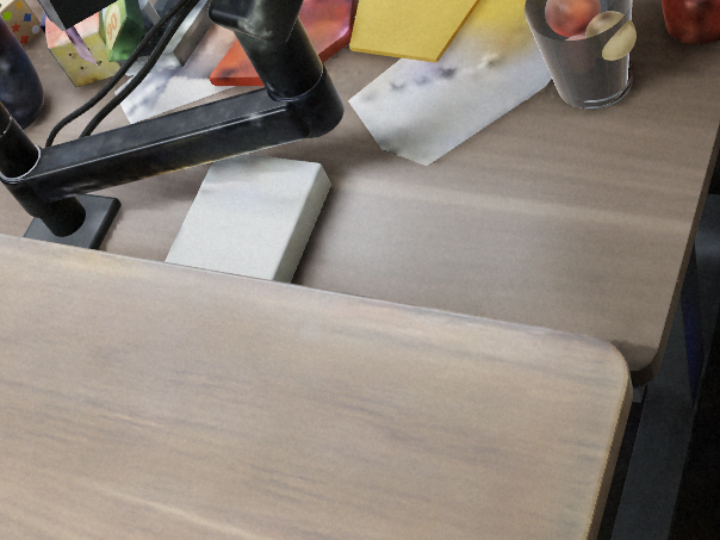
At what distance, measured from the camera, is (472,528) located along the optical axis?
627mm

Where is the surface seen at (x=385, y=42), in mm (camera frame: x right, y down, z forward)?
(23, -204, 991)

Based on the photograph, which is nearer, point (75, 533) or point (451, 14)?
point (75, 533)

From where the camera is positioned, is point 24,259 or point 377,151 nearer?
point 24,259

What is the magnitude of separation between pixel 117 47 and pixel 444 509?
59.1cm

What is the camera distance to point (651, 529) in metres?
1.442

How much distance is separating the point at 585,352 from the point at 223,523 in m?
0.244

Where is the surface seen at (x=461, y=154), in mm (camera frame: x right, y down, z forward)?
(83, -95, 905)

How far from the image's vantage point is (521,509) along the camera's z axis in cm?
62.5

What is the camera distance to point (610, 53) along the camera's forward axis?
82.5 cm

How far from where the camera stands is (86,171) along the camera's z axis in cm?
88.6

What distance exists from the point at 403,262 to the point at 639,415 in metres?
0.818

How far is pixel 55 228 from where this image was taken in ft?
3.148

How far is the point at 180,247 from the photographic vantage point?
2.944 feet

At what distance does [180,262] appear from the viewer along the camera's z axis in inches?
34.97

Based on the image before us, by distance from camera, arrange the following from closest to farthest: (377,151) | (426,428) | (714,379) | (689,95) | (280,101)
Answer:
(426,428) → (280,101) → (689,95) → (377,151) → (714,379)

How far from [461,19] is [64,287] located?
0.420m

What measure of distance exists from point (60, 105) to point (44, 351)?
0.376 meters

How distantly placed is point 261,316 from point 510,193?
23.7cm

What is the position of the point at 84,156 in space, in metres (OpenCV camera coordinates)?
(-0.222, -0.091, 0.884)

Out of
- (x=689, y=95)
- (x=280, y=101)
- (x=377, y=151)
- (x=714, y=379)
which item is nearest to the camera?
(x=280, y=101)

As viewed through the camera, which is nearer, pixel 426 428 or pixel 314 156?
pixel 426 428

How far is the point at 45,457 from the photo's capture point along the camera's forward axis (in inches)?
29.15
